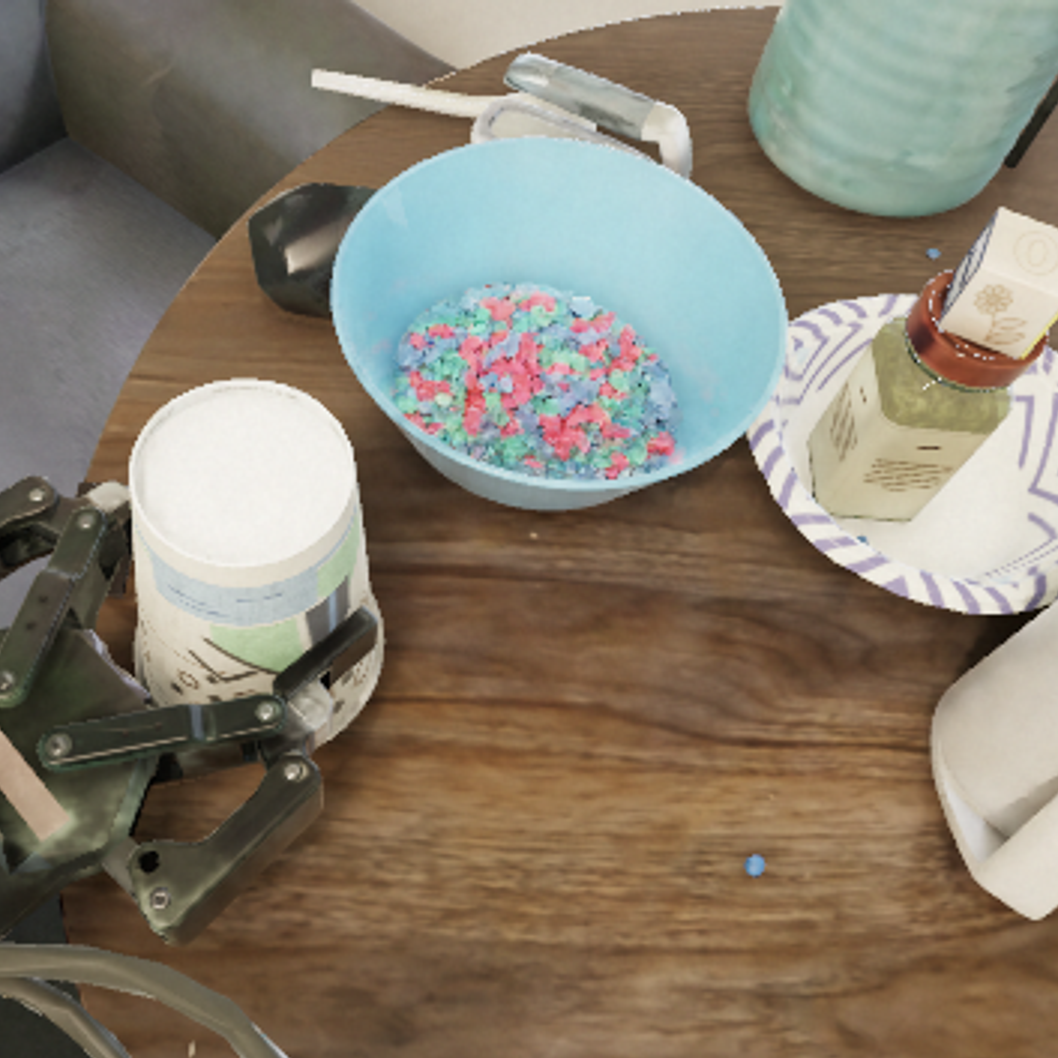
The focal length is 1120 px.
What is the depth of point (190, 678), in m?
0.34
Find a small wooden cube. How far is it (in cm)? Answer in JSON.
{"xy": [1035, 259], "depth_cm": 35.3}
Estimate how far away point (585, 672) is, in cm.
42.5
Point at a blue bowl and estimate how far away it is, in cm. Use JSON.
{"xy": [702, 325], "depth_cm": 47.1}
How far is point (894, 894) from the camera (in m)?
0.39
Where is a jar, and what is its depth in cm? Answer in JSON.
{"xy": [918, 427], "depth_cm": 40.3}
